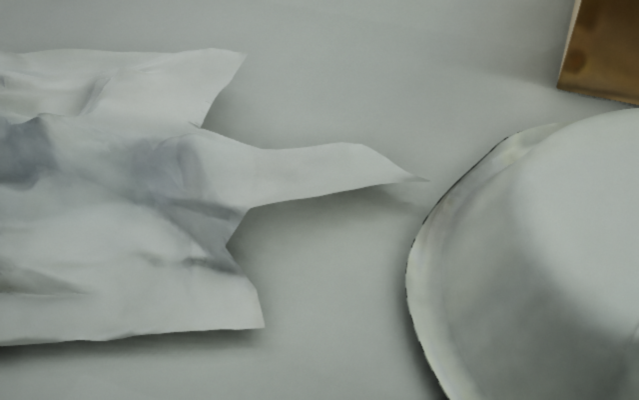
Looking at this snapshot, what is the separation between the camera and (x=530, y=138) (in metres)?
0.249

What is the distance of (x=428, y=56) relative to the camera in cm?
29.1

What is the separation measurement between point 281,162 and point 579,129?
9.0cm

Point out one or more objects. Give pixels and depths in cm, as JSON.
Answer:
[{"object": "crumpled white paper", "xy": [80, 232], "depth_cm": 20.4}]

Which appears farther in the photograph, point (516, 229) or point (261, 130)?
point (261, 130)

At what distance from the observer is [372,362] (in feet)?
0.623

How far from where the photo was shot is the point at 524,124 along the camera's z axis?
0.848 feet

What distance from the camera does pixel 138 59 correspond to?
0.869 ft

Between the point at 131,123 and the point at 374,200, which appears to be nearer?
the point at 131,123

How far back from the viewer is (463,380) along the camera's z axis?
18.1cm

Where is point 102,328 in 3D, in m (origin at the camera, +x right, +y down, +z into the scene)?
(-0.060, 0.036, 0.191)

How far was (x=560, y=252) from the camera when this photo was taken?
0.169 meters

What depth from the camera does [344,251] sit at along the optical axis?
0.714ft

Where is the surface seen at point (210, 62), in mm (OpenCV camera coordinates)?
(-37, -47, 235)

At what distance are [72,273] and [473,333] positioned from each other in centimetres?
11.4

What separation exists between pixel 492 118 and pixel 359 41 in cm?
7.3

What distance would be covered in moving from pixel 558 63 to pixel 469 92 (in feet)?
0.143

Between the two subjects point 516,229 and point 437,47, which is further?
point 437,47
